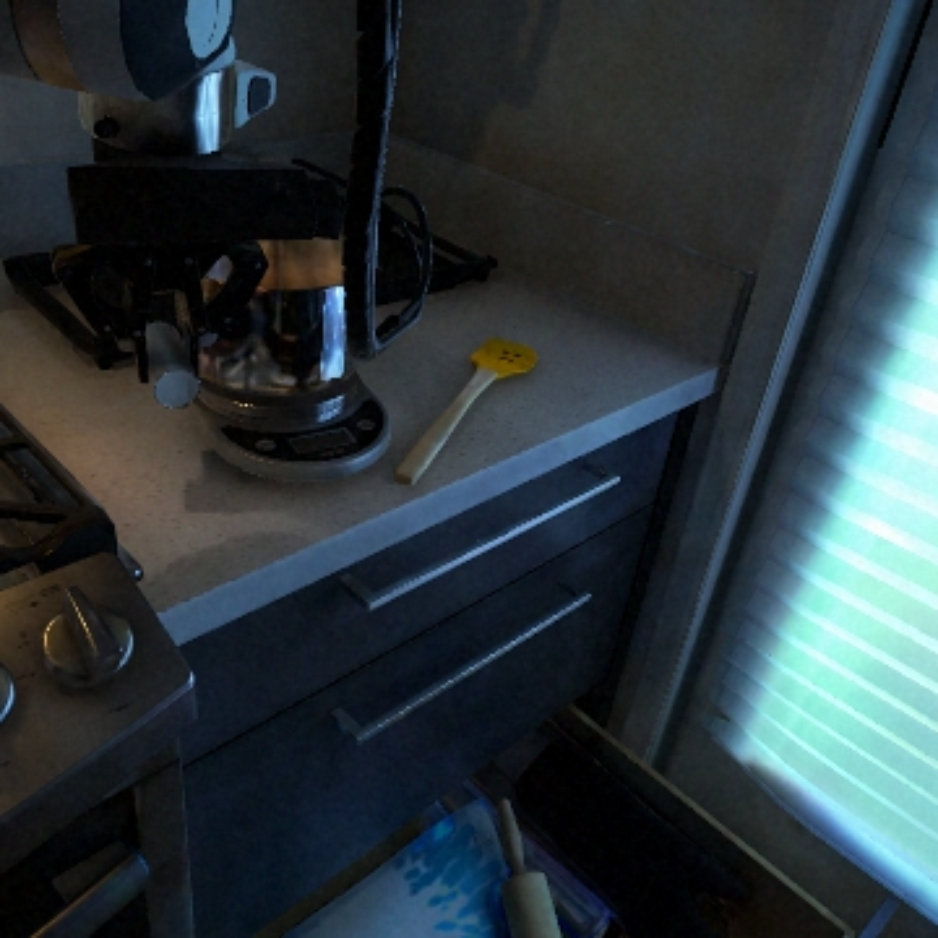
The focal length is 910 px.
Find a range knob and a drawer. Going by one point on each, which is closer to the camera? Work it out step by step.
Range knob: pixel (100, 634), depth: about 51.3 cm
Drawer: pixel (402, 723), depth: about 95.6 cm
Comparison: 51.3 < 95.6
Closer to the camera: range knob
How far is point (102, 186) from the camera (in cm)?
48.1
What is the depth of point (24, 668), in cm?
52.2
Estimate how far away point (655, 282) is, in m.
1.07
